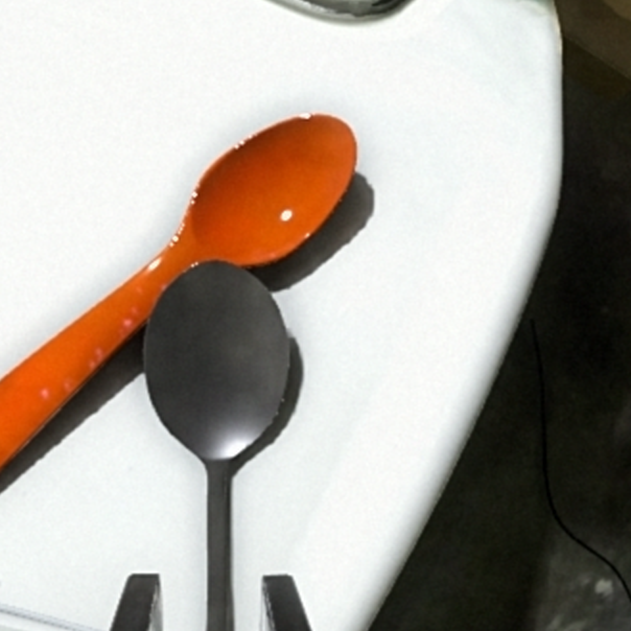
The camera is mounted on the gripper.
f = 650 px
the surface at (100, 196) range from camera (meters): 0.178
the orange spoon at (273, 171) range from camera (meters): 0.181
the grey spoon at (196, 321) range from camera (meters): 0.173
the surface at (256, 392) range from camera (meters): 0.179
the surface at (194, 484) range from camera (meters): 0.180
